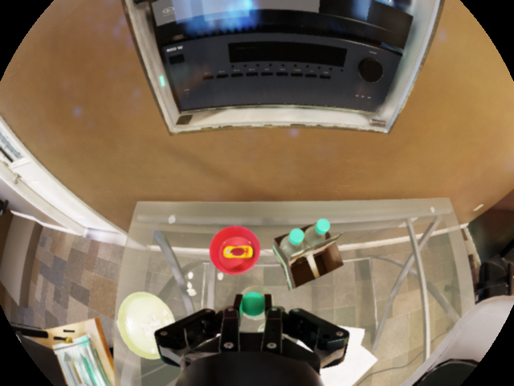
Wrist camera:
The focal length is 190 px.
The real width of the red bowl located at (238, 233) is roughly 121 millimeters.
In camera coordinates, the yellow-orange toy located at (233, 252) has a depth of 457 millimeters.
